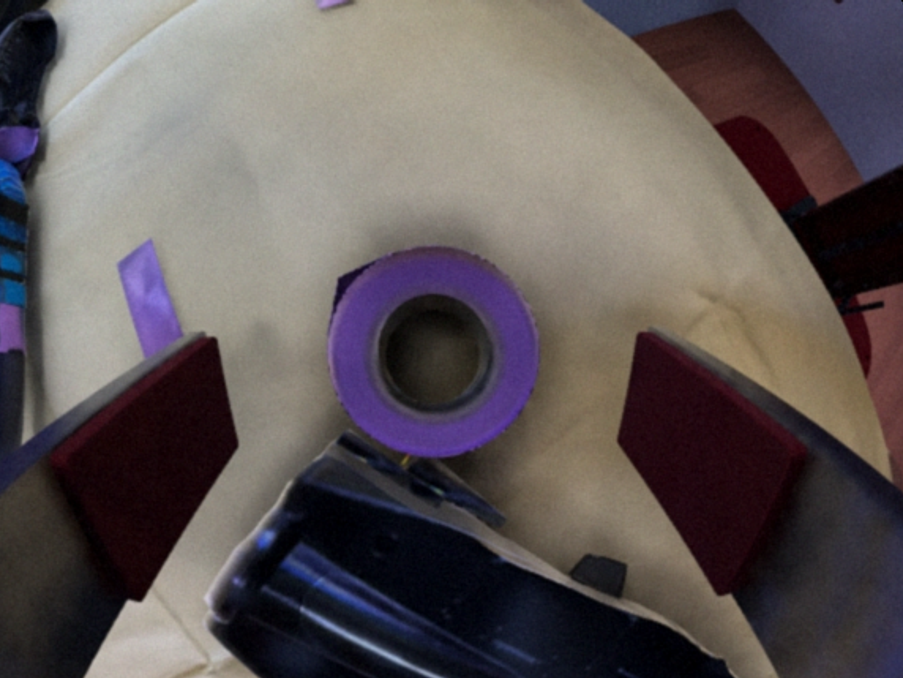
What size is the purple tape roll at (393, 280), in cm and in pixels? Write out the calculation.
Physical size ~ 4.4 cm
Edges: (327, 350), (539, 350)
Size in pixels = 539 - 327 = 212 px
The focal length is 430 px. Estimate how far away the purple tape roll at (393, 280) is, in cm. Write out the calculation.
Depth = focal length * physical size / size in pixels = 430 * 4.4 / 212 = 8.9 cm
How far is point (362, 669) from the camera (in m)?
0.082
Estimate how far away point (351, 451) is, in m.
0.095
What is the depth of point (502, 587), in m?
0.080
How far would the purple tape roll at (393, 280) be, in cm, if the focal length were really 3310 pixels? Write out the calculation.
Depth = focal length * physical size / size in pixels = 3310 * 4.4 / 212 = 68.7 cm
